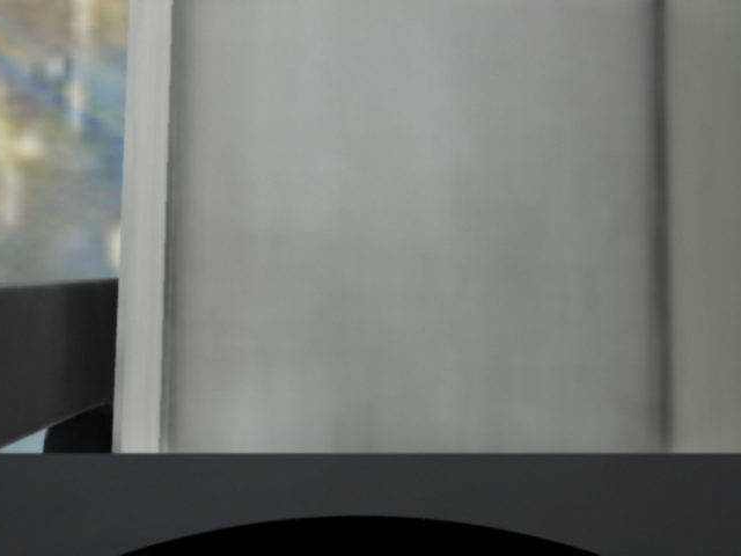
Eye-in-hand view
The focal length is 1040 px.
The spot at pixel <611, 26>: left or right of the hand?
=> Right.
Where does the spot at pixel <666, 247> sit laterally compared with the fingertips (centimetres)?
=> 2.0 centimetres right.
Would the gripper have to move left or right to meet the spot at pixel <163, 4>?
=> Left.
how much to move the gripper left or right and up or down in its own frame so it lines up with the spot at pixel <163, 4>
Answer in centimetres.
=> 3.0 centimetres left / 3.1 centimetres up.
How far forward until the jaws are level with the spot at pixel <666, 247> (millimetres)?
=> 12 millimetres.
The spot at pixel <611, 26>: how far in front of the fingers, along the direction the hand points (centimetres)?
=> 2.4 centimetres.
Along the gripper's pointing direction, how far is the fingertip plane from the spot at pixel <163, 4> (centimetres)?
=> 0.6 centimetres.
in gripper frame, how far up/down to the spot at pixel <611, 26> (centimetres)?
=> 2.6 centimetres up.
